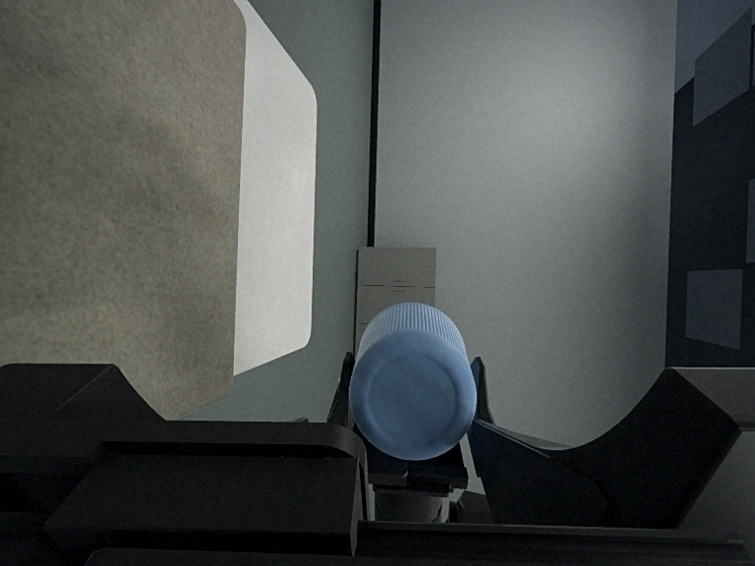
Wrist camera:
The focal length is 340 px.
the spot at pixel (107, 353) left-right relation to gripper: left
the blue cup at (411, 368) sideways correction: 0.01 m right
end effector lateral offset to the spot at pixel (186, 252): 0.22 m left
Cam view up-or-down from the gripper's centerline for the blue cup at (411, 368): up
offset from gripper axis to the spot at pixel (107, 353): 0.24 m left and 0.05 m down
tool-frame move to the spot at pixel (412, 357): 0.01 m right, 0.03 m up and 0.01 m forward
